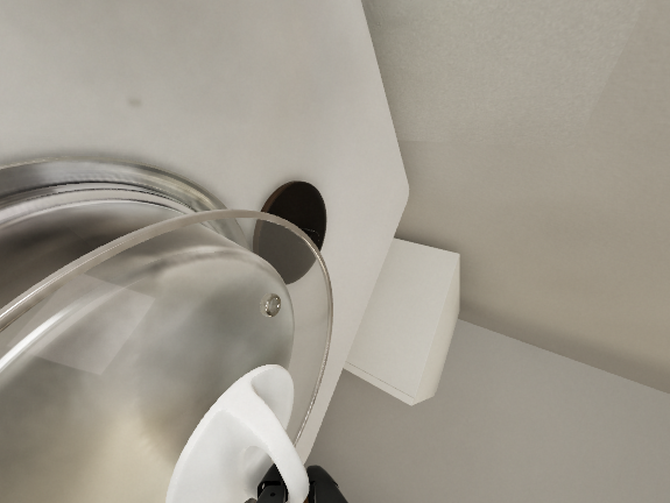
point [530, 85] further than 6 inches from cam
Yes
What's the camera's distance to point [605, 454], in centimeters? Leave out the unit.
144.1
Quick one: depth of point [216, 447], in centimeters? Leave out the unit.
10.1
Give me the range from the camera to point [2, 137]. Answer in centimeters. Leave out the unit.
11.6
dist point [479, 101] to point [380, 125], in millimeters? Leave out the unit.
142
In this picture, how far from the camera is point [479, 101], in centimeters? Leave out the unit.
38.9
